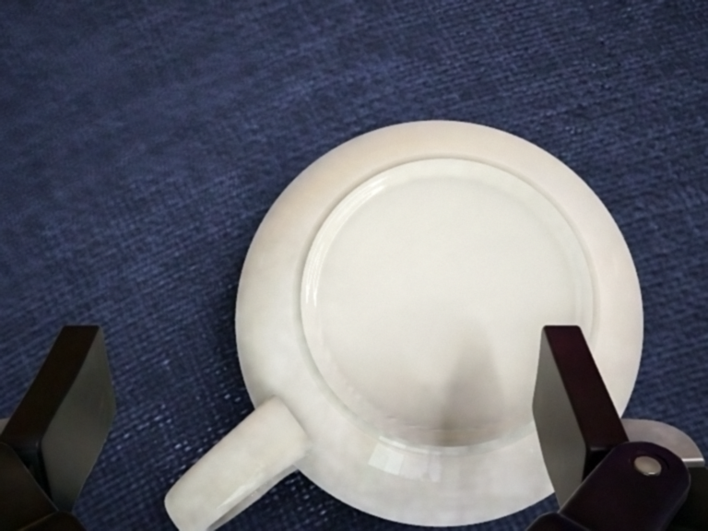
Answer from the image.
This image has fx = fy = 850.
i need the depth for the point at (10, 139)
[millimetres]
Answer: The point at (10, 139) sits about 317 millimetres away.
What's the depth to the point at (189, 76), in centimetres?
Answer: 32.0 centimetres.
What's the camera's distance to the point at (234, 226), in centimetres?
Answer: Close to 30.8 centimetres.
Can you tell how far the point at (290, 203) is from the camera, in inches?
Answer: About 9.0 inches.
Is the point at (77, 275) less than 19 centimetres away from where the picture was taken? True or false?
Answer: False.
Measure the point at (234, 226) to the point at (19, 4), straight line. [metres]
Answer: ~0.123 metres
